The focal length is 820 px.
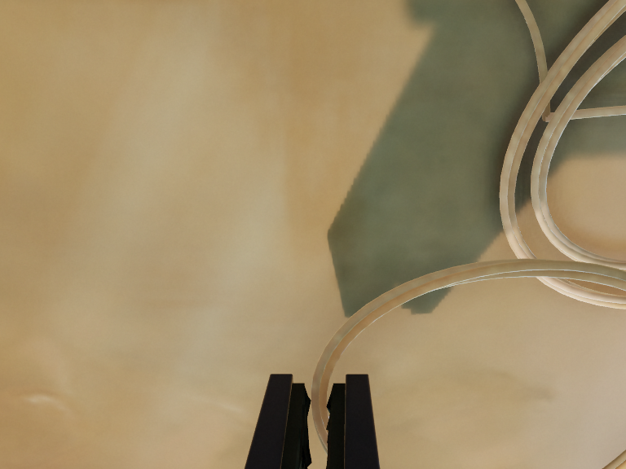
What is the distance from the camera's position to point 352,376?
0.433 feet

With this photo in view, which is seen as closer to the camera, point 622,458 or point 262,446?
point 262,446

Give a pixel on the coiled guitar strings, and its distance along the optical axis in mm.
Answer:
(512, 228), 143 mm

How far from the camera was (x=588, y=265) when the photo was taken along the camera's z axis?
0.114 metres

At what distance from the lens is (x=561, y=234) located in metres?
0.142

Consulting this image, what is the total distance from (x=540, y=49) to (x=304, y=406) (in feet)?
0.214

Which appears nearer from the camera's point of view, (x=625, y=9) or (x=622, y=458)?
(x=625, y=9)

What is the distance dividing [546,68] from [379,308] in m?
0.045

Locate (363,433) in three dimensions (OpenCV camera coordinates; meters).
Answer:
(0.007, 0.029, 0.117)

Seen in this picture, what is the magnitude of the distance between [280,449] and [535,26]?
71mm

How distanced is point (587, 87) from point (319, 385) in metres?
0.062

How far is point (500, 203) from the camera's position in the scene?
0.138m

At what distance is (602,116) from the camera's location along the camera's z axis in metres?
0.127

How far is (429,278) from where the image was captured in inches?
4.55

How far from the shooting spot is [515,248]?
14.5 cm

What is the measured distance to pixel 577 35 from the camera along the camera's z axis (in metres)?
0.120

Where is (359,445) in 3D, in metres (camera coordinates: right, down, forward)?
(0.007, 0.030, 0.115)
